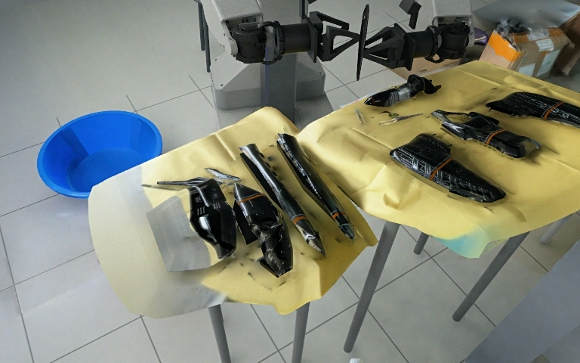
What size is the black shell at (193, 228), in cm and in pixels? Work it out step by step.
Actual span ≈ 16.7 cm
Edges: (156, 243), (235, 213)
Apparent span = sqrt((235 - 156)^2 + (243 - 213)^2) = 85 px
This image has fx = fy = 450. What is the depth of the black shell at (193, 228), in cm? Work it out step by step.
Distance = focal length * actual span / apparent span = 450 * 16.7 / 85 = 88.4 cm
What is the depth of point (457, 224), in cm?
78.5
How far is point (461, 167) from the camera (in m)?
0.87
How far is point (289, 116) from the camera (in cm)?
182.9
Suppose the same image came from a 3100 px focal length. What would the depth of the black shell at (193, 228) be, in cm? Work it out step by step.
Distance = focal length * actual span / apparent span = 3100 * 16.7 / 85 = 609.1 cm
